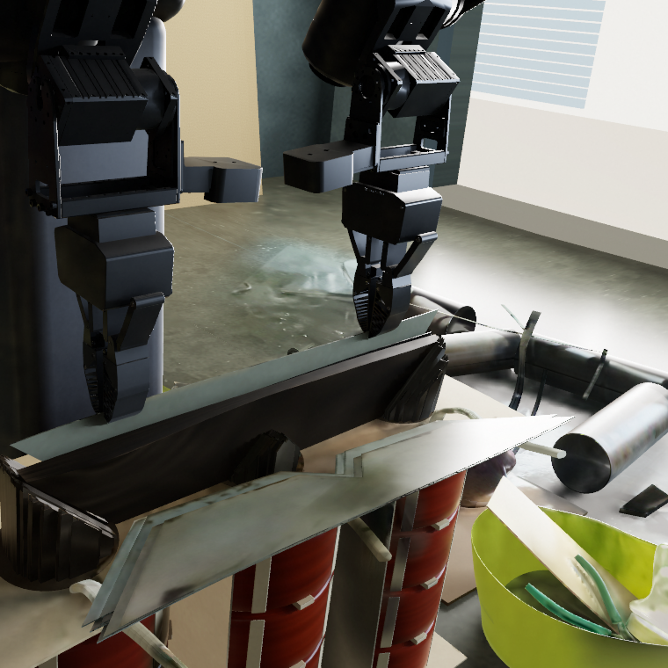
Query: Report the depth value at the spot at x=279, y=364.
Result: Approx. 73.0 centimetres
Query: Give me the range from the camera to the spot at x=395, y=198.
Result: Approx. 72.1 centimetres
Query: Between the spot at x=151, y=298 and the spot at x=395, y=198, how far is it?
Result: Approx. 27.3 centimetres
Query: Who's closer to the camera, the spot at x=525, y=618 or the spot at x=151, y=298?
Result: The spot at x=151, y=298
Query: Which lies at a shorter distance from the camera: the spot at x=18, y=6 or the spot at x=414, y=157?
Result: The spot at x=18, y=6
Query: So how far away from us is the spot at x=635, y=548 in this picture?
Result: Approx. 126.4 centimetres
